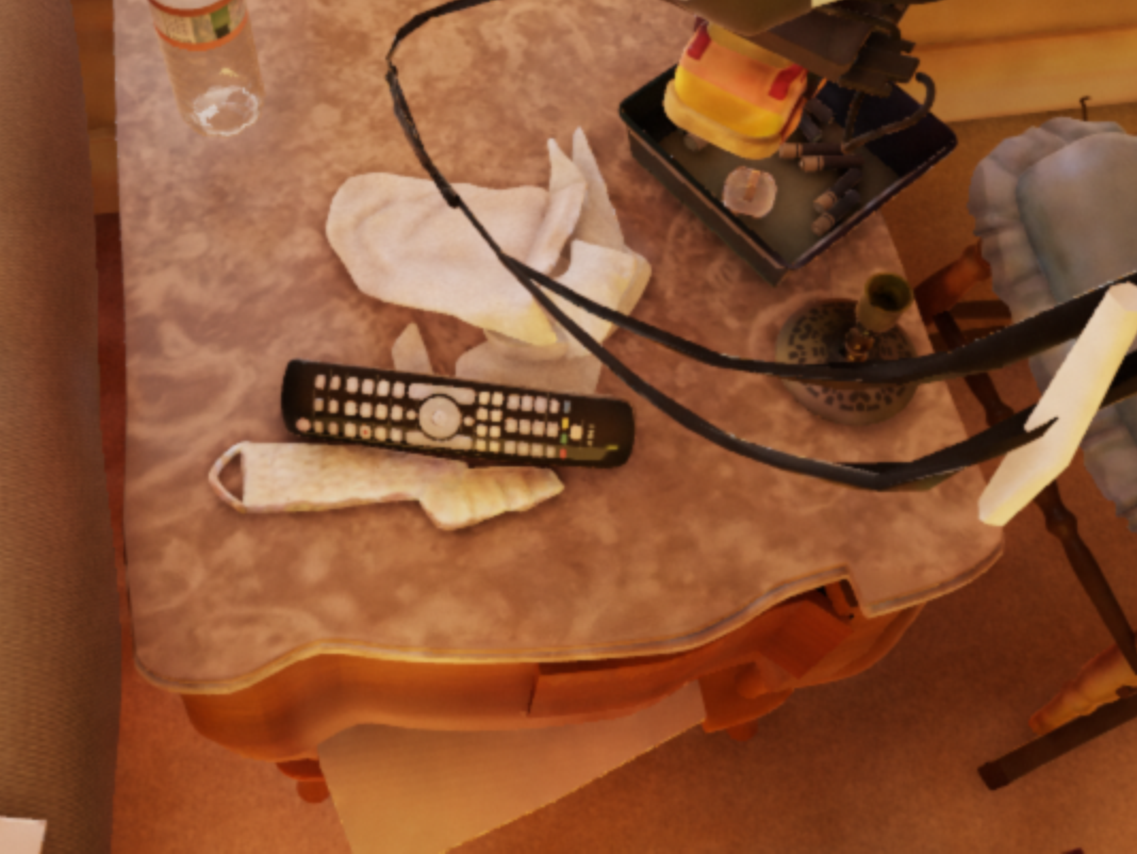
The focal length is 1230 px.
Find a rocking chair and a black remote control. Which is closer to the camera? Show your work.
Rocking chair: at (1112, 682), depth: about 109.3 cm
Black remote control: at (363, 414), depth: about 75.2 cm
Depths: 75.2 < 109.3
Closer to the camera: black remote control
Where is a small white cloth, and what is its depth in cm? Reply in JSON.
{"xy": [367, 478], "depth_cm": 76.0}
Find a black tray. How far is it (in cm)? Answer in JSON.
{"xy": [750, 241], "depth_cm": 81.3}
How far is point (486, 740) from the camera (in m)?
1.040
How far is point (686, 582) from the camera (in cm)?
74.0
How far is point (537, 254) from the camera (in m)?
0.794
